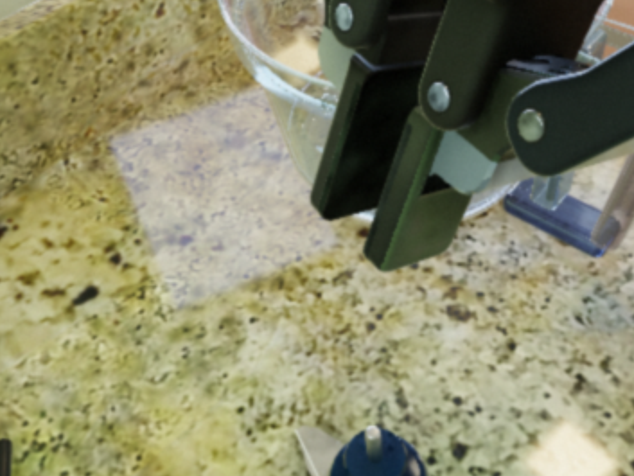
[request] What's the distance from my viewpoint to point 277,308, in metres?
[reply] Point 277,308 is at a depth of 0.46 m.
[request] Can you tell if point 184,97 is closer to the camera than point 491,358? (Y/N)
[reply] N
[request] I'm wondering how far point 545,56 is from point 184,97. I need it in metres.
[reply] Point 184,97 and point 545,56 are 0.47 m apart.
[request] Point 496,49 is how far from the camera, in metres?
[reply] Relative to the camera, point 496,49 sits at a depth of 0.12 m.
